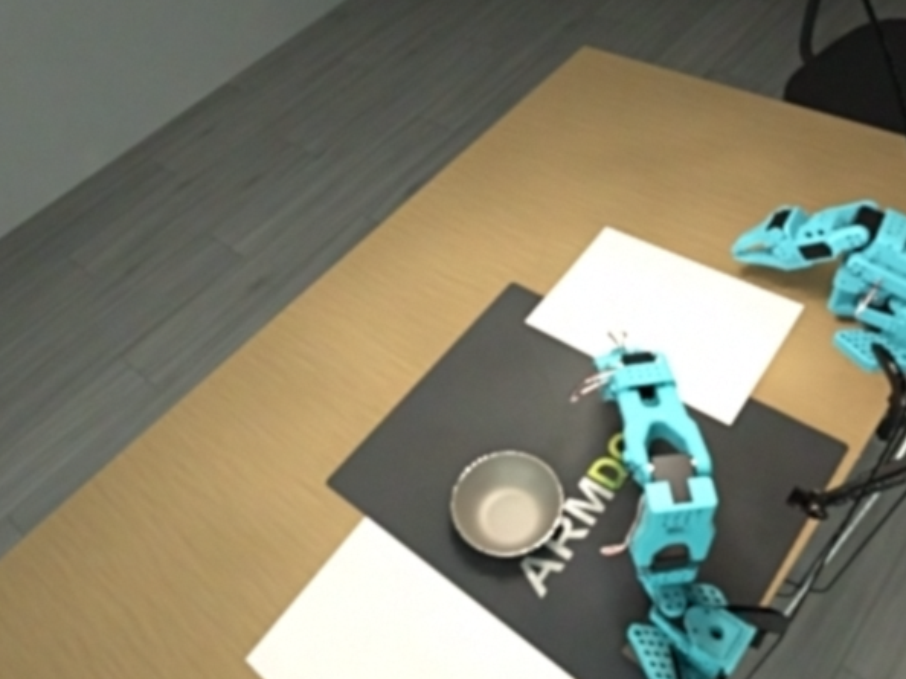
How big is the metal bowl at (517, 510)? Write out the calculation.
Physical size ≈ 12.1 cm
Opposite edges: (468, 542), (545, 465)
Size in pixels = sqrt((545 - 468)^2 + (542 - 465)^2) = 109 px
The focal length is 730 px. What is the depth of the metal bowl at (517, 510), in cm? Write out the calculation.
Depth = focal length * physical size / size in pixels = 730 * 12.1 / 109 = 81.0 cm
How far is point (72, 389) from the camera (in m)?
2.088
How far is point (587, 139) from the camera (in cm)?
122.2
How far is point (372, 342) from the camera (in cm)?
103.1
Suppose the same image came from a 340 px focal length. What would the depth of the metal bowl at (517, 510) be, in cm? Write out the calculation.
Depth = focal length * physical size / size in pixels = 340 * 12.1 / 109 = 37.7 cm
